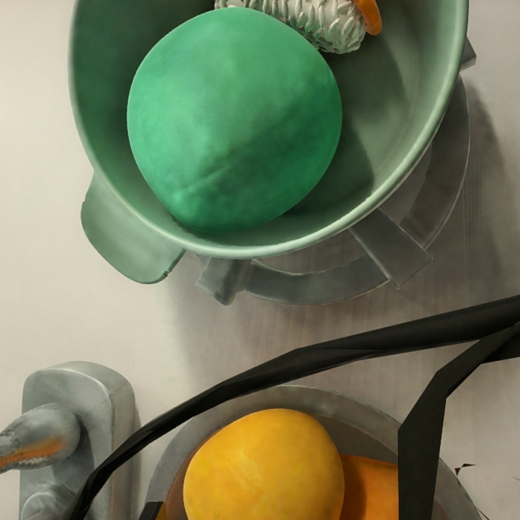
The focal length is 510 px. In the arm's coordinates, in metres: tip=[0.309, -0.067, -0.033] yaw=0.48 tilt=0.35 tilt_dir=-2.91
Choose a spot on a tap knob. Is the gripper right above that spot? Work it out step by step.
Tap knob: pixel (45, 440)
Where the gripper would land: (321, 457)
Gap right in the picture ≈ -0.111 m
Gap up in the picture ≈ 0.013 m
Picture right, in the arm's axes = (cos(yaw), sin(yaw)) = (cos(0.48), sin(0.48)) = (0.887, 0.462)
Picture up, in the arm's axes = (-sin(yaw), cos(yaw)) = (-0.462, 0.887)
Move = gap right × picture right + gap up × picture up = -0.111 × (0.887, 0.462) + 0.013 × (-0.462, 0.887) = (-0.104, -0.040) m
Goal = tip + move = (0.309, -0.067) + (-0.104, -0.040) = (0.205, -0.107) m
Distance to move = √((-0.104)² + (-0.040)²) = 0.111 m
Lined up (within 0.02 m)? 0.111 ≥ 0.02, so no
